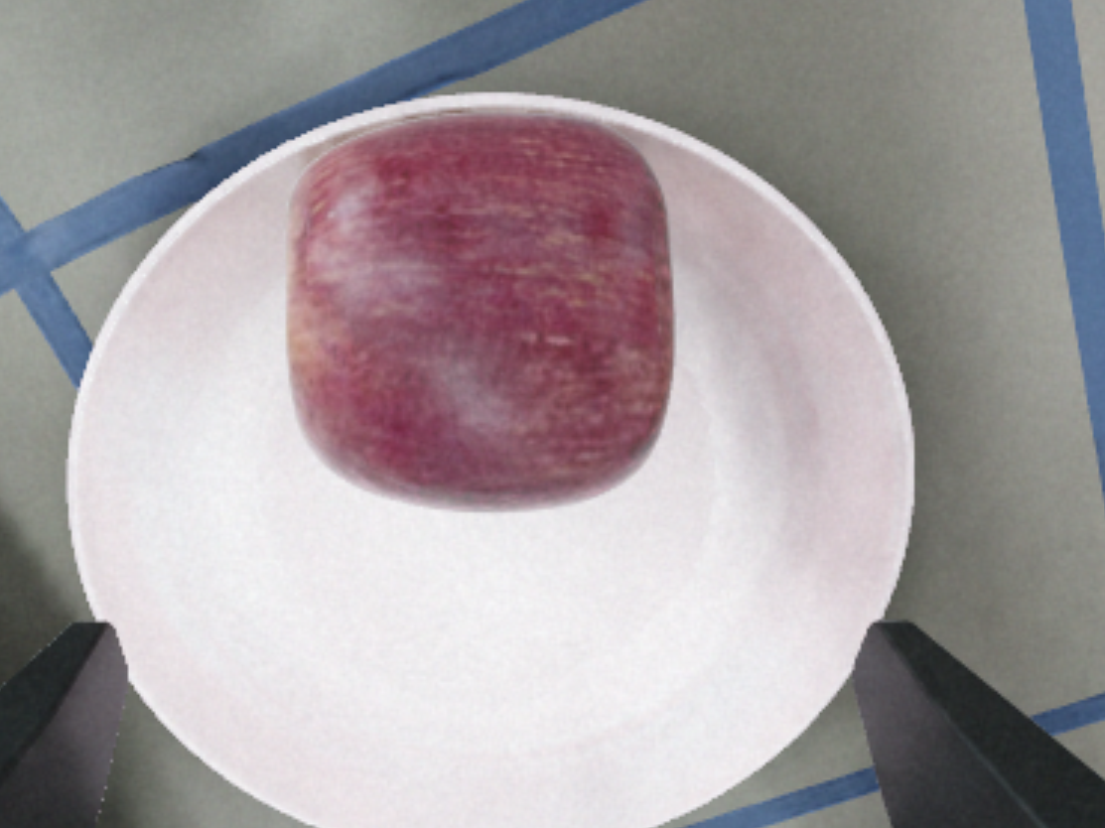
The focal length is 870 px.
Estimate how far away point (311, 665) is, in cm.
24.3
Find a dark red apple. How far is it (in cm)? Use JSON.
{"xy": [531, 275], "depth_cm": 13.1}
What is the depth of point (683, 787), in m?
0.234
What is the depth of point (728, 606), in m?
0.236
